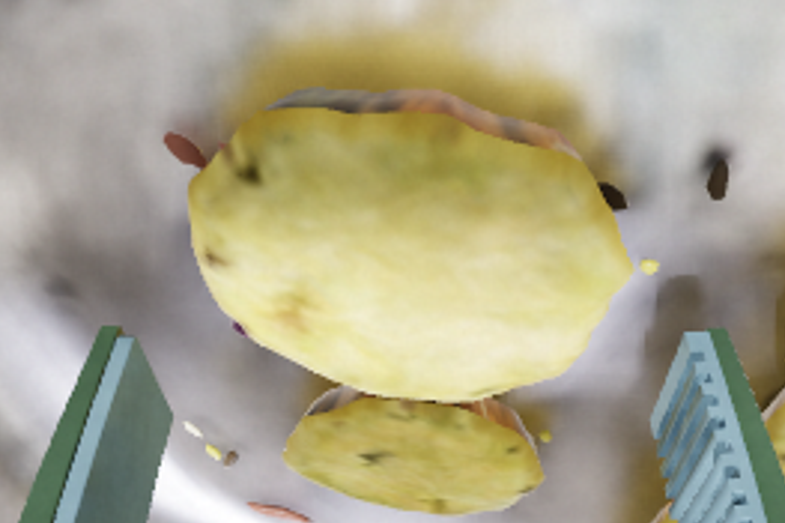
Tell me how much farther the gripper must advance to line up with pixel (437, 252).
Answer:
0.014 m
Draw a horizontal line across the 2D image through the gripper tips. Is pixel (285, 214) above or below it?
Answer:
Above
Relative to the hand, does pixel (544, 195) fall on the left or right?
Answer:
Right
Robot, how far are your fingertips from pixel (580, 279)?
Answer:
0.032 m
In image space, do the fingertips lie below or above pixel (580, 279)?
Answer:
Below
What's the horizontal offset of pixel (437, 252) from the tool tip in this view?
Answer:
Right 0.004 m
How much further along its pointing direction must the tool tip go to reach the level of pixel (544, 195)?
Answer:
0.010 m
